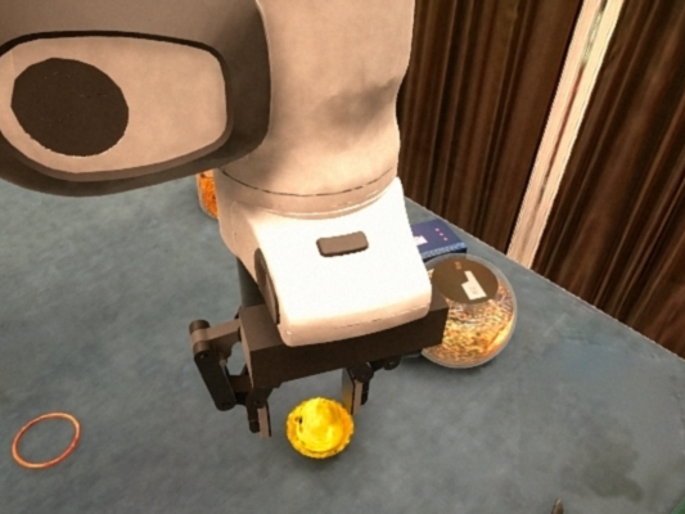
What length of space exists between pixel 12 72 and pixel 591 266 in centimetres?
82.1

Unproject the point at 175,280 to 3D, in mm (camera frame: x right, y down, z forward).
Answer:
(-162, 23, 569)

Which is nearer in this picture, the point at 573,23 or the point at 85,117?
the point at 85,117

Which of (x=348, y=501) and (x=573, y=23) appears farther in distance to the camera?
(x=573, y=23)

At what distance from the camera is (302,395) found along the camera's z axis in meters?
0.470

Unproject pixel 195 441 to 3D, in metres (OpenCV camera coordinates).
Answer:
(-0.109, 0.138, 0.437)

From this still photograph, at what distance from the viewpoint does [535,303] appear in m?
0.556

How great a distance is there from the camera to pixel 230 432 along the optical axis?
0.443 m

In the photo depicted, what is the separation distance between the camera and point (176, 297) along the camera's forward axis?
55.2cm

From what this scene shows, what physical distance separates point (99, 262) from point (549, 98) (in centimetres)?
61.0

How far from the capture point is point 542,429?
45.0 centimetres

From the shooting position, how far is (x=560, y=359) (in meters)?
0.504

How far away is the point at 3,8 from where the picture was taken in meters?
0.161

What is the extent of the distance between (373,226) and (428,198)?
2.733ft

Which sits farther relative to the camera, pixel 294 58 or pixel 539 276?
pixel 539 276

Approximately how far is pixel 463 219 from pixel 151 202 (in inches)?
21.38

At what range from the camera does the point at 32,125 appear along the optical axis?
18.0 cm
